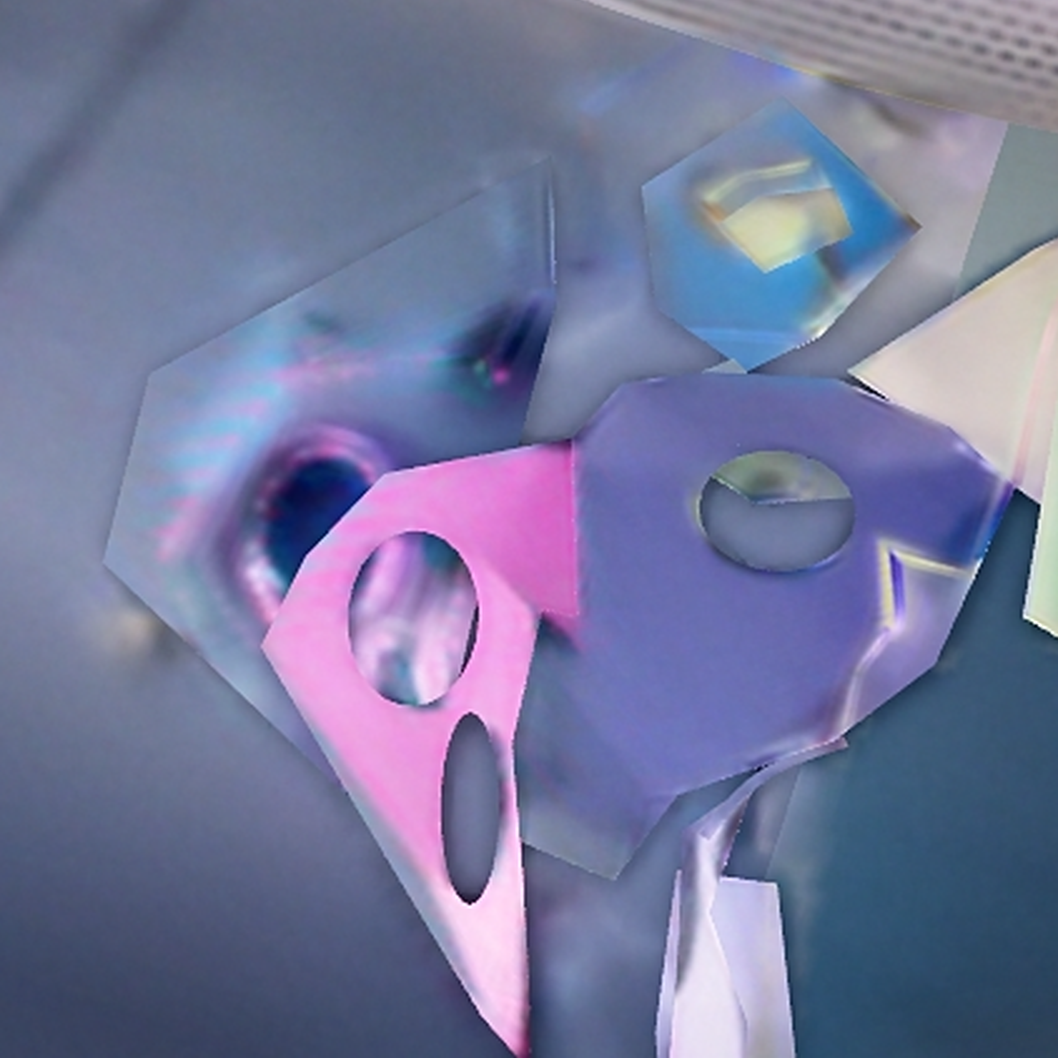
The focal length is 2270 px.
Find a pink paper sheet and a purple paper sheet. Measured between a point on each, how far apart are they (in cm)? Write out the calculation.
Pink paper sheet: at (402, 758), depth ~ 77.5 cm
Purple paper sheet: at (720, 698), depth ~ 79.0 cm
Difference across the image ~ 11.0 cm
Depth difference = 79.0 - 77.5 = 1.5 cm
Straight-line distance = sqrt(difference across the image**2 + depth difference**2) = sqrt(11.0**2 + 1.5**2) = 11.1 cm
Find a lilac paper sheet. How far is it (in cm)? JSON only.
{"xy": [715, 979], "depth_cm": 74.8}
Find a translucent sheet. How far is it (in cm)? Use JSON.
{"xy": [407, 357], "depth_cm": 84.7}
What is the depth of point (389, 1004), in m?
0.744
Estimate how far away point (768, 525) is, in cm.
82.4
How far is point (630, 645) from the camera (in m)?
0.798
